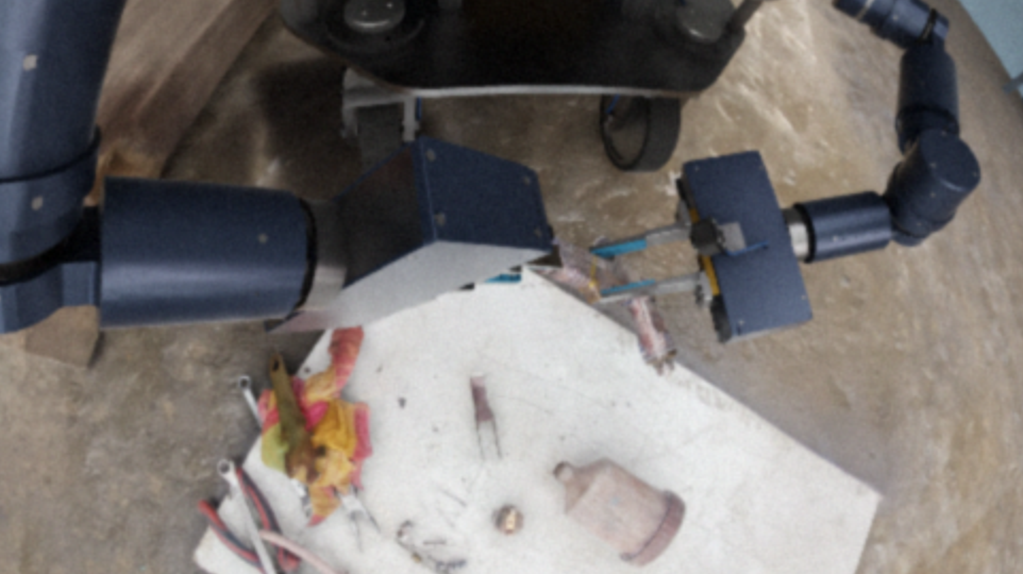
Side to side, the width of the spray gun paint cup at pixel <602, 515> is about 8.0 centimeters.
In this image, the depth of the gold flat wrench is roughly 46.6 centimeters.
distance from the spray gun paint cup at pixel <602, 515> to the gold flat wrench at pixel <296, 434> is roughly 33.3 centimeters
